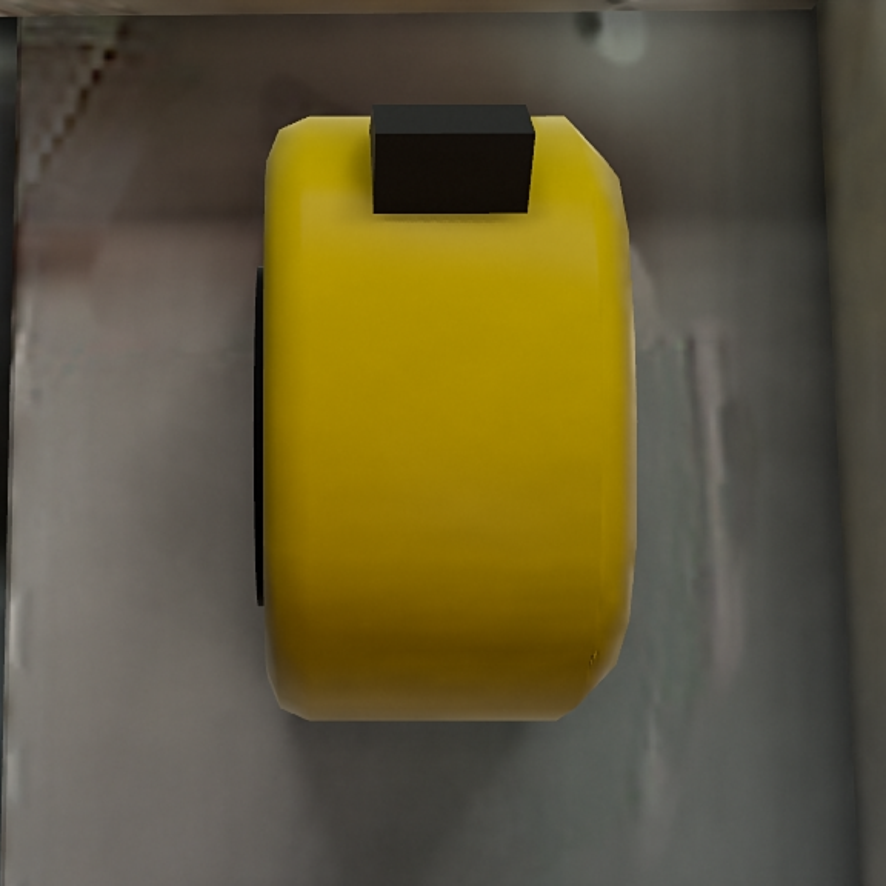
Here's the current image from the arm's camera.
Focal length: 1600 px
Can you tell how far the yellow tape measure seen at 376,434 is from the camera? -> 0.133m.
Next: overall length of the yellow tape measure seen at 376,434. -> 0.054m.
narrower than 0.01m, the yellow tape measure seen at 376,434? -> No.
